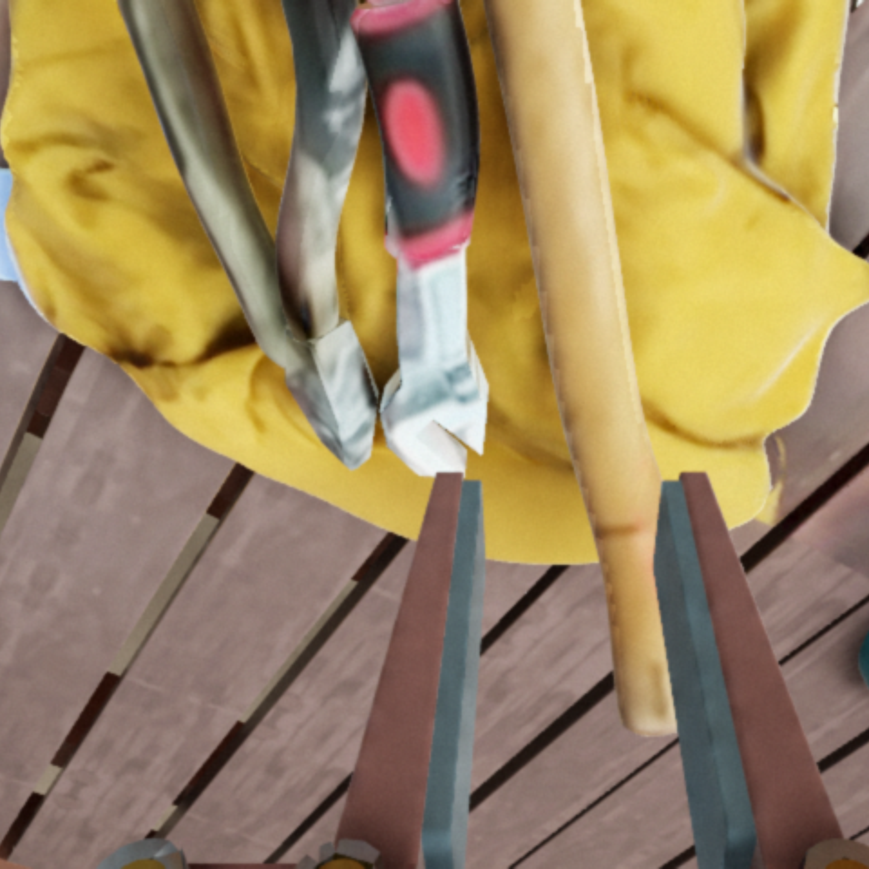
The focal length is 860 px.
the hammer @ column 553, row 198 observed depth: 20 cm
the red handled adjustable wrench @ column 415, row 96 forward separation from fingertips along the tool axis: 10 cm
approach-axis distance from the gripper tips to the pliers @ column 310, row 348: 10 cm
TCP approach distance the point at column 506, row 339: 12 cm
